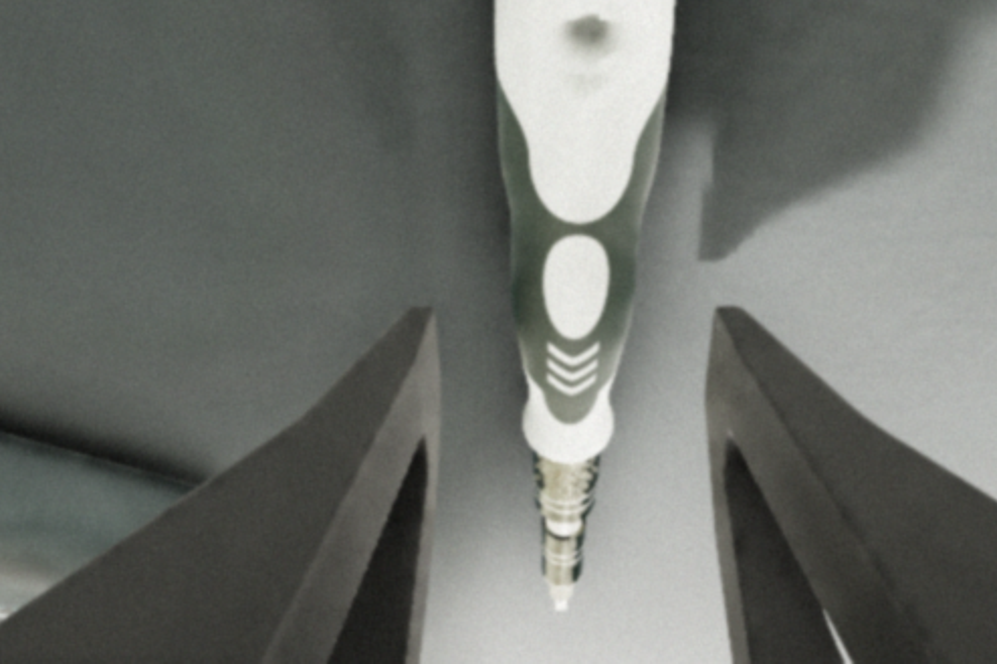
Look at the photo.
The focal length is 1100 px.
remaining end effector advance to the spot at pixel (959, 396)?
20 mm
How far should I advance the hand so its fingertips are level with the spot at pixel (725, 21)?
7 mm
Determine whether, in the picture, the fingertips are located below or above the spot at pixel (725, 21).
below
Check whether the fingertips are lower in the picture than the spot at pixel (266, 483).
no
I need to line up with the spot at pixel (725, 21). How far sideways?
right 15 mm
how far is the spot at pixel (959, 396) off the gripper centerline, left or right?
right 56 mm
